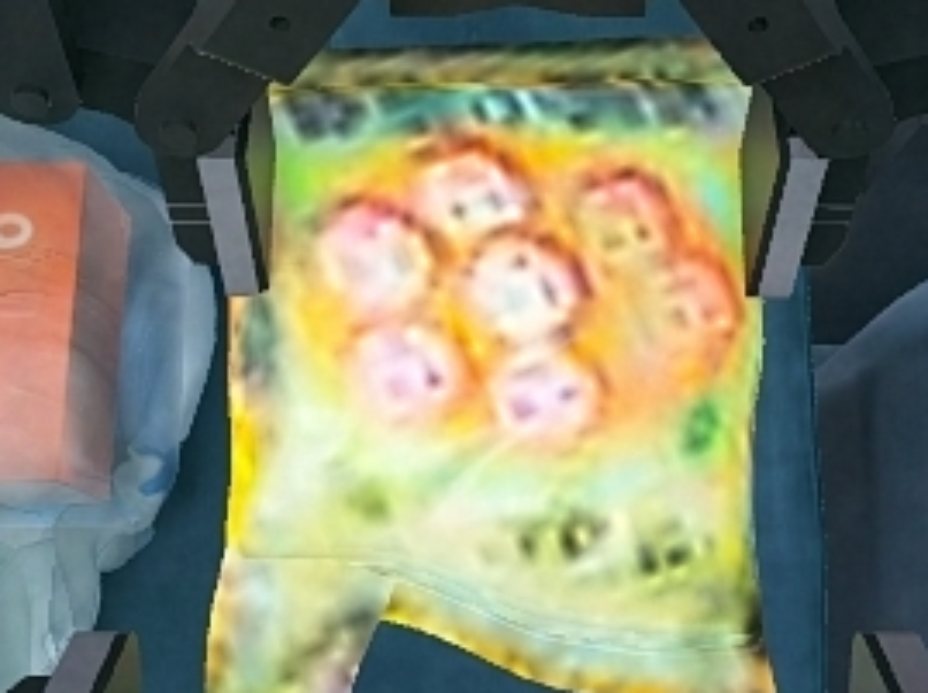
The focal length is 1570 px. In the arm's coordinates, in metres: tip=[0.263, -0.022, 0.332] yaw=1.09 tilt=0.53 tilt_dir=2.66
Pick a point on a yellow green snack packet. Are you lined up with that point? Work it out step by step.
Yellow green snack packet: pixel (546, 477)
Where the gripper would land: (486, 666)
Offset right in the picture ≈ 0.008 m
Offset up in the picture ≈ 0.027 m
Picture right, in the arm's axes = (cos(yaw), sin(yaw)) = (cos(1.09), sin(1.09)) = (0.462, 0.887)
Picture up, in the arm's axes = (-sin(yaw), cos(yaw)) = (-0.887, 0.462)
Move = offset right · picture right + offset up · picture up = 0.008 · (0.462, 0.887) + 0.027 · (-0.887, 0.462) = (-0.020, 0.020) m
Goal = tip + move = (0.263, -0.022) + (-0.020, 0.020) = (0.243, -0.002) m
Distance to move = √((-0.020)² + 0.020²) = 0.028 m
Lined up (within 0.02 m)? 0.028 ≥ 0.02, so no
